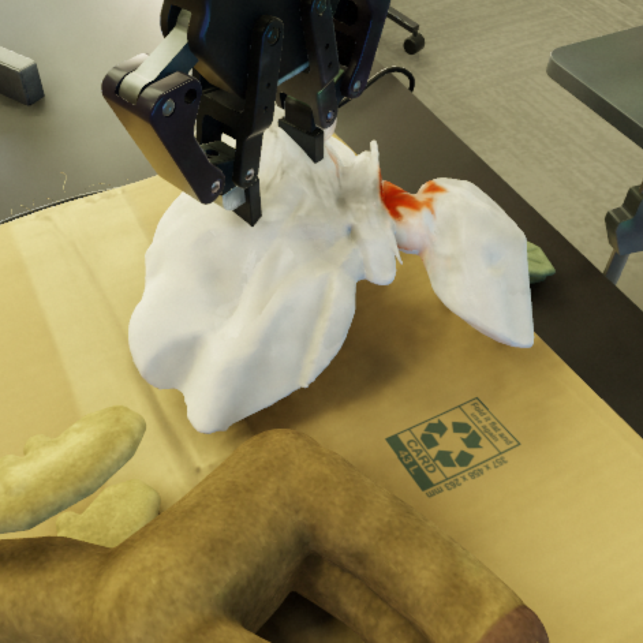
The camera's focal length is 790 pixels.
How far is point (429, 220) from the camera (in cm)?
33.7
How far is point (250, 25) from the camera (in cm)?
27.4
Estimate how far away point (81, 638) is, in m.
0.24
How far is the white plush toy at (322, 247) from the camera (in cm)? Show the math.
Real size ≈ 15.8 cm
Opposite edges: (142, 297), (494, 201)
Size in the image = √((494 − 142)² + (297 − 201)²) = 365 px
Distance = focal length × real size / size in the image = 790 × 15.8 / 365 = 34.2 cm
